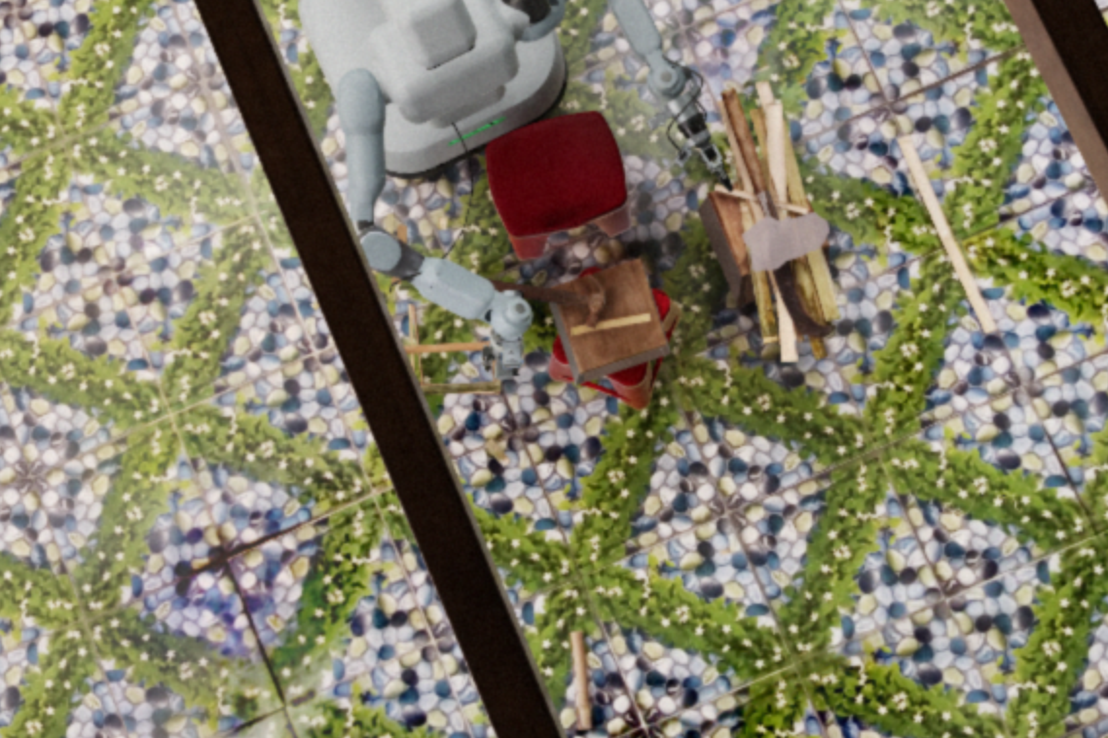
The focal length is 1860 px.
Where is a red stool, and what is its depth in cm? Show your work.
Pixel: (536, 184)
Endpoints: (494, 202), (622, 165)
Size in the image = sqrt((622 - 494)**2 + (202 - 165)**2) = 133 px
Real size ~ 32.8 cm
Distance = focal length * real size / size in the image = 1860 * 32.8 / 133 = 458.7 cm
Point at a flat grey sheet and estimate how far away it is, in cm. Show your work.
Pixel: (774, 248)
Endpoints: (749, 250), (827, 224)
Size in the image = sqrt((827 - 749)**2 + (250 - 224)**2) = 82 px
Real size ~ 19.4 cm
Distance = focal length * real size / size in the image = 1860 * 19.4 / 82 = 440.0 cm
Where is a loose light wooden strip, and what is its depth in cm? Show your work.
Pixel: (949, 234)
Endpoints: (902, 136), (991, 332)
Size in the image = sqrt((991 - 902)**2 + (332 - 136)**2) = 215 px
Real size ~ 55.5 cm
Distance = focal length * real size / size in the image = 1860 * 55.5 / 215 = 480.1 cm
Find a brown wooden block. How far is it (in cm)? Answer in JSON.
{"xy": [639, 349], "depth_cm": 438.2}
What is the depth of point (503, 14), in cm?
412.7
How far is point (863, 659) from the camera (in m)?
4.597
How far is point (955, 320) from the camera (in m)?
4.707
